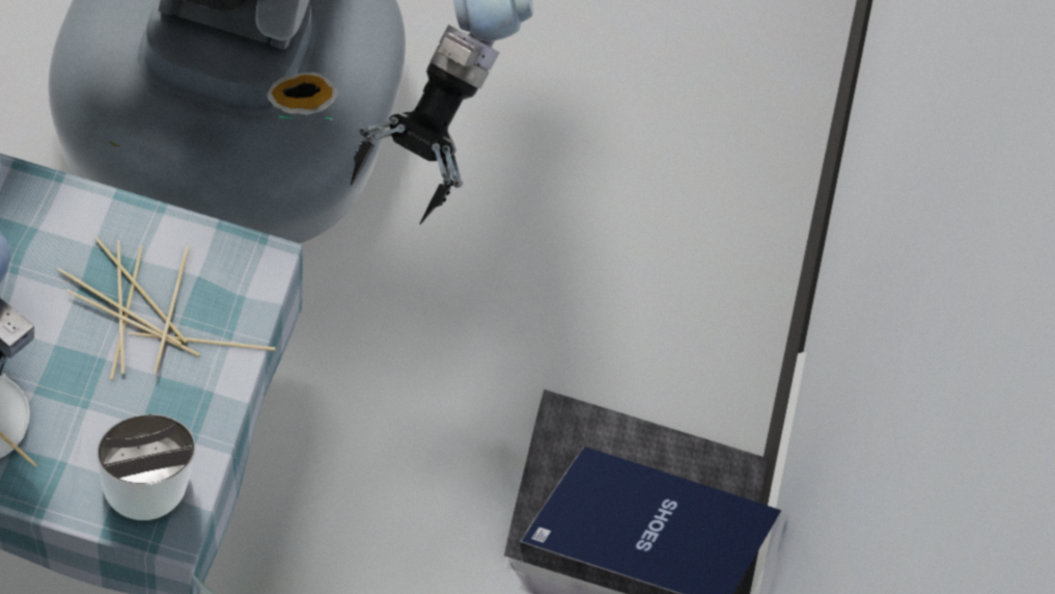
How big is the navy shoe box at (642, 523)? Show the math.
Physical span ≈ 32.7 cm
Edge pixels: (550, 493), (752, 559)
Span in the image = √((752 − 550)² + (559 − 493)²) = 213 px
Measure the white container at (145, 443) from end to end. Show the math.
Physical span ≈ 13.5 cm
Edge pixels: (146, 414), (146, 520)
Span in the image = 520 − 414 = 106 px
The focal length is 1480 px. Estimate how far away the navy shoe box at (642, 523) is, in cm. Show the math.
Distance = focal length × physical span / span in the image = 1480 × 32.7 / 213 = 227.2 cm
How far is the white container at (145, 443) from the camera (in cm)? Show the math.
Distance = focal length × physical span / span in the image = 1480 × 13.5 / 106 = 188.5 cm
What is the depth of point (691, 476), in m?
2.451
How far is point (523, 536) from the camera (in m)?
2.316
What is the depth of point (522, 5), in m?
1.844
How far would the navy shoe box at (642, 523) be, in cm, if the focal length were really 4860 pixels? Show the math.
Distance = focal length × physical span / span in the image = 4860 × 32.7 / 213 = 746.1 cm
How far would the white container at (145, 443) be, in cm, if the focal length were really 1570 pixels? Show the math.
Distance = focal length × physical span / span in the image = 1570 × 13.5 / 106 = 200.0 cm
